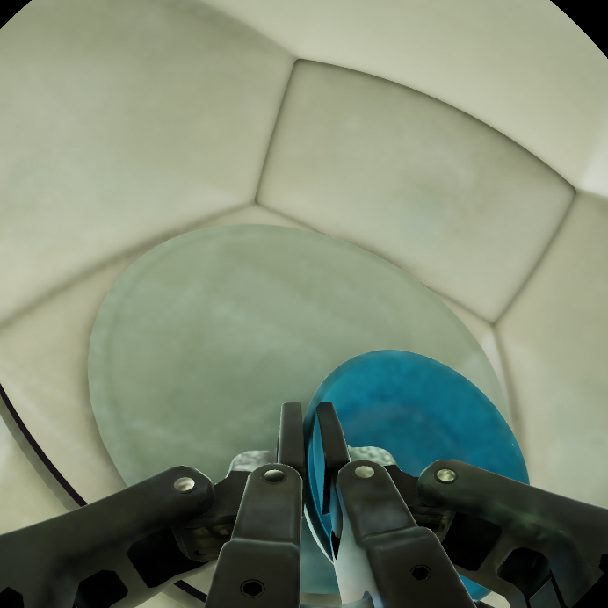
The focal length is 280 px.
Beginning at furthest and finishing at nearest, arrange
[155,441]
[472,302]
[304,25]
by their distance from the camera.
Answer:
1. [472,302]
2. [304,25]
3. [155,441]

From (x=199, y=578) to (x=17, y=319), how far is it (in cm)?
18.0

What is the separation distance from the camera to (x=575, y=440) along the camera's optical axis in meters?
0.11

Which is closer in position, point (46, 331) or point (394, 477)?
point (394, 477)

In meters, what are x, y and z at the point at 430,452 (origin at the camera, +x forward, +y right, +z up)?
(0.128, 0.070, -0.080)

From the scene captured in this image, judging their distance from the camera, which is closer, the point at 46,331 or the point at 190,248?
the point at 46,331

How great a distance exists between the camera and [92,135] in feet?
0.38

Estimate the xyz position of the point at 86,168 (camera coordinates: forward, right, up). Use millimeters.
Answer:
(125, -136, 88)

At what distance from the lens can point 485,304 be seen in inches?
11.96

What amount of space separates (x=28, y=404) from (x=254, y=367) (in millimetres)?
127

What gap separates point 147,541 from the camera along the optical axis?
39 millimetres

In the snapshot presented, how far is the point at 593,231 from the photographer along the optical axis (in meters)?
0.16

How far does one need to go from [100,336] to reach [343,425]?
0.14 meters

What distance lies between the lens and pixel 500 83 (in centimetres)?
10.8

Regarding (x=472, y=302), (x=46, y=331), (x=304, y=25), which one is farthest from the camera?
(x=472, y=302)

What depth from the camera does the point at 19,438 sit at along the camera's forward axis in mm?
91

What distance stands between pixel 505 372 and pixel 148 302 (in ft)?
1.06

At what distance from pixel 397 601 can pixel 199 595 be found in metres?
0.09

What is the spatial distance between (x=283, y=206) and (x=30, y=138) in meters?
0.30

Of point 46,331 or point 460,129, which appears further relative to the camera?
point 460,129

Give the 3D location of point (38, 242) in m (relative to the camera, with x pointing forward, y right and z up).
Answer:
(0.115, -0.164, 0.040)

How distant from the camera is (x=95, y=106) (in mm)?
105

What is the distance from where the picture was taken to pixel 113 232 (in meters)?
0.18
